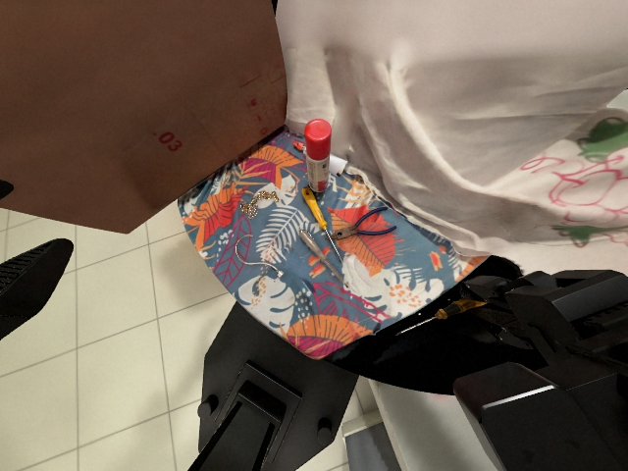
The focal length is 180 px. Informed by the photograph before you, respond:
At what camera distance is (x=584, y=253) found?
0.977 ft

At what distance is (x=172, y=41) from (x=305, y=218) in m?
0.28

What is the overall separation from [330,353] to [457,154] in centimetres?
34.0

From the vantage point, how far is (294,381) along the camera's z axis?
70.3 cm

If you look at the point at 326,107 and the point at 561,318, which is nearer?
the point at 561,318

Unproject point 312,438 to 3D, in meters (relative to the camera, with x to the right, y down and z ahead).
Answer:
(-0.005, 0.728, 0.656)

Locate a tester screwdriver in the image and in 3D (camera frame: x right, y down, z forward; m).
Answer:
(320,254), at (0.011, 0.034, 0.324)

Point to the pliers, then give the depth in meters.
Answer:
(346,231), 0.336 meters

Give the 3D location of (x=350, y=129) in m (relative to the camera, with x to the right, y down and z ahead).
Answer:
(0.066, -0.190, 0.326)

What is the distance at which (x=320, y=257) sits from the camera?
0.33 m

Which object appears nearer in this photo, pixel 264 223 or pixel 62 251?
pixel 62 251

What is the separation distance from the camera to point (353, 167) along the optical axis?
0.37 meters

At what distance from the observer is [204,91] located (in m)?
0.25

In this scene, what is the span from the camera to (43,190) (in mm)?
220

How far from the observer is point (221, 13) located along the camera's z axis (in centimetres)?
20.9

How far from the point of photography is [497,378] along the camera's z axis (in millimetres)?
110

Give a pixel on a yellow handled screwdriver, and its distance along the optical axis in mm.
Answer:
[309, 198], 349 mm

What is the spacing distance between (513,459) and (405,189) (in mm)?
305

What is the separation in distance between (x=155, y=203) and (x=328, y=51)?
38.8 cm

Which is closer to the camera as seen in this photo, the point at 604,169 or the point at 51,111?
the point at 51,111
